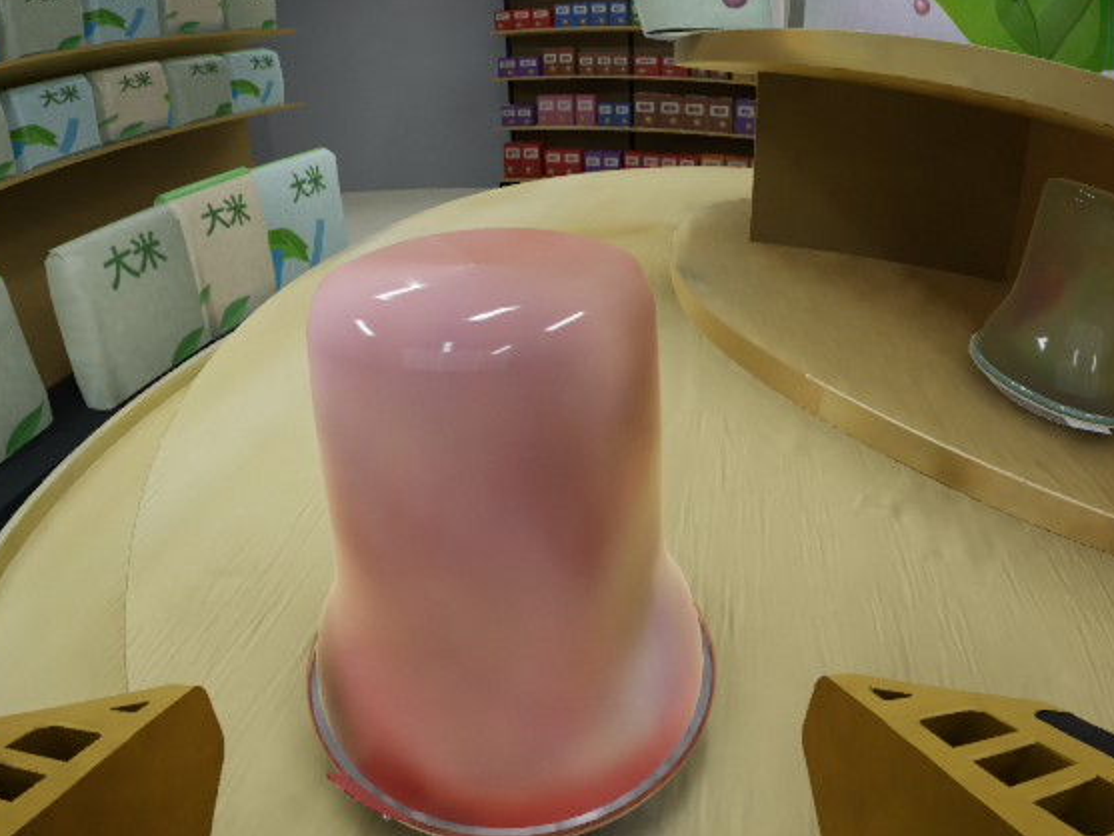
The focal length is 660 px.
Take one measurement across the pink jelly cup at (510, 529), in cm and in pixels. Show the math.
True span ≈ 5.1 cm
Edge pixels: (330, 530), (663, 529)
Apparent span = sqrt((663 - 330)^2 + (530 - 529)^2) = 333 px
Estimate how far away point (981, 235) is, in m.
0.352
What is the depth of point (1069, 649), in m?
0.136
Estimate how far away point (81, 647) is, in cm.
34.4
